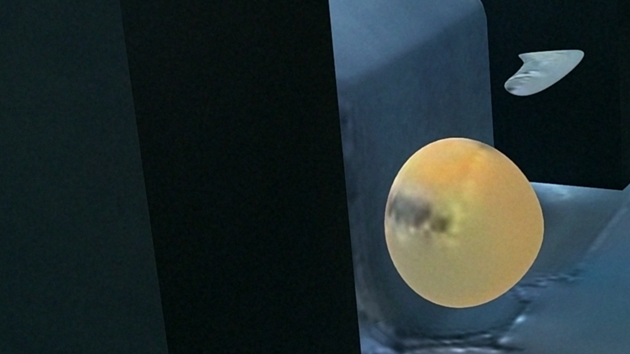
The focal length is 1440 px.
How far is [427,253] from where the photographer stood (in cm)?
67.8

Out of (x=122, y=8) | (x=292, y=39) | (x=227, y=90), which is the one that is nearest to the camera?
(x=122, y=8)

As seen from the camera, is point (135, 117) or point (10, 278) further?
point (10, 278)

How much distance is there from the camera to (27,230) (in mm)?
567

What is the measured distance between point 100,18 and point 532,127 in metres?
0.54

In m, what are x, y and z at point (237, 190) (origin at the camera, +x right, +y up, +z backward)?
(-0.031, -0.005, -0.579)

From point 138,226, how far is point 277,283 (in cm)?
9.4

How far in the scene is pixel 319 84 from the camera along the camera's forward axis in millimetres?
627

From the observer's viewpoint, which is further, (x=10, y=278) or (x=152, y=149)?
(x=10, y=278)

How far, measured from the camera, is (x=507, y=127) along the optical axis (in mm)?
1011

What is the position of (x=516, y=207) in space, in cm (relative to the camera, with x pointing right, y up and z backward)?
(9.5, -1.4, -67.5)

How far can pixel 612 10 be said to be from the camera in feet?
3.10

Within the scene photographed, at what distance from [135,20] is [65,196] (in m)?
0.08

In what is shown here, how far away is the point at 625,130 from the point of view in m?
0.97

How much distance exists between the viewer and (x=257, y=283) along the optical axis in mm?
598

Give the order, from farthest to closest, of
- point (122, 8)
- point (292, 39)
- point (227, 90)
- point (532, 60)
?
point (532, 60) > point (292, 39) > point (227, 90) > point (122, 8)

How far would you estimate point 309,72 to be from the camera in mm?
619

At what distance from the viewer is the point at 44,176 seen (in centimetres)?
55.3

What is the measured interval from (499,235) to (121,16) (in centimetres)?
23.8

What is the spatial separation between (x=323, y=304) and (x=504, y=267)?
3.61 inches

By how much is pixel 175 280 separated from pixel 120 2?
4.33 inches

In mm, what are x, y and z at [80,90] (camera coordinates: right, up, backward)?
(-86, 32, -529)

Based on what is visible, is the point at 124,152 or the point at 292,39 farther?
the point at 292,39
